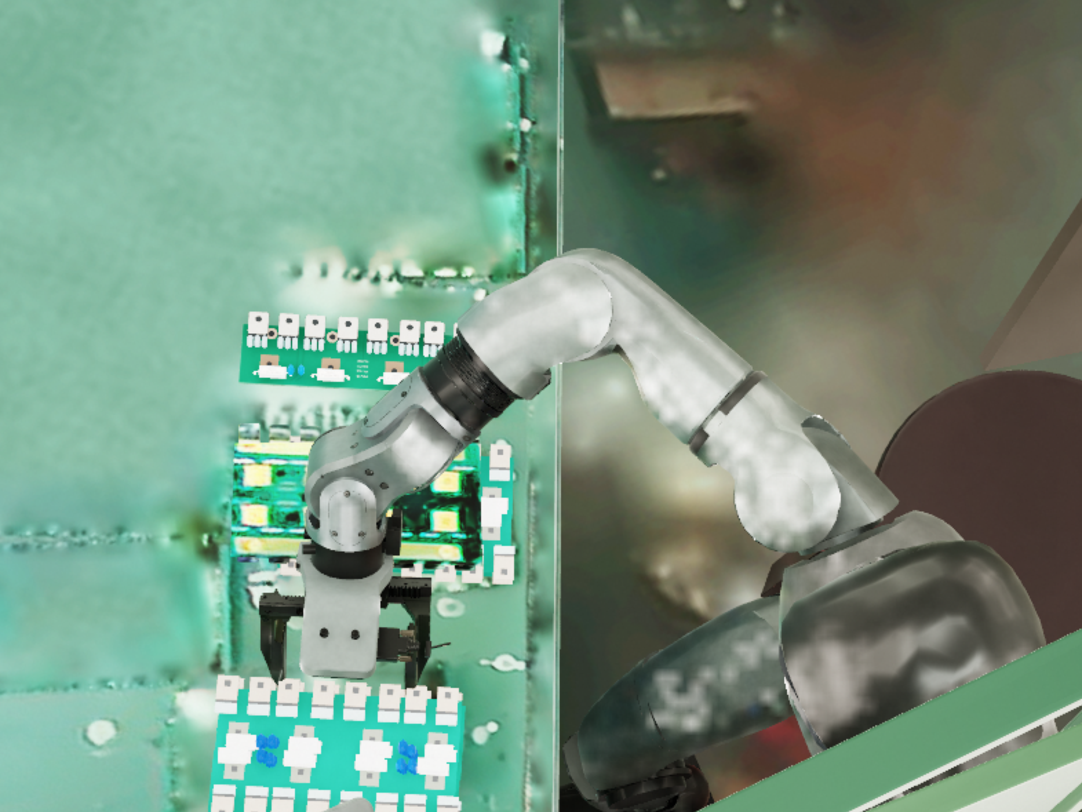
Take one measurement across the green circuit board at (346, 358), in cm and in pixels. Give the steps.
Real size ≈ 5.4 cm
Endpoints: (345, 388), (349, 317)
Size in pixels = √((349 - 345)² + (388 - 317)²) = 71 px
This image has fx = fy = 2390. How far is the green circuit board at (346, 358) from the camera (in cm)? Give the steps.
Depth = focal length × real size / size in pixels = 2390 × 5.4 / 71 = 181.8 cm
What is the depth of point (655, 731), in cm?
194.2
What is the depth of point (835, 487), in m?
1.47
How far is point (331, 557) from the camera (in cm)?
157.7
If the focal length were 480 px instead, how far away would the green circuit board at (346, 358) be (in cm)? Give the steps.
Depth = focal length × real size / size in pixels = 480 × 5.4 / 71 = 36.5 cm
